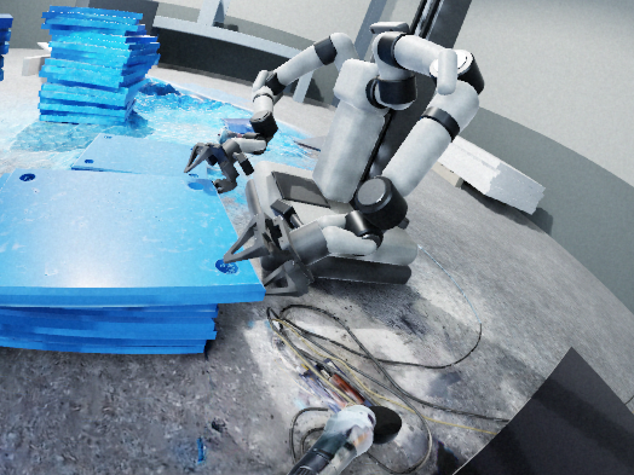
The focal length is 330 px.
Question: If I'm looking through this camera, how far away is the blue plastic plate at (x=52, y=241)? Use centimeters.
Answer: 39 centimetres.

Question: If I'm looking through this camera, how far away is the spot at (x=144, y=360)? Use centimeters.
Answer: 55 centimetres.

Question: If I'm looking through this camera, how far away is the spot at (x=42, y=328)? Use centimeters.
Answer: 40 centimetres.

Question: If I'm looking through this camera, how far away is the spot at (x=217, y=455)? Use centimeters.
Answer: 45 centimetres.

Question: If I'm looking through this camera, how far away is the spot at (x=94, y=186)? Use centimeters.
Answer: 56 centimetres.

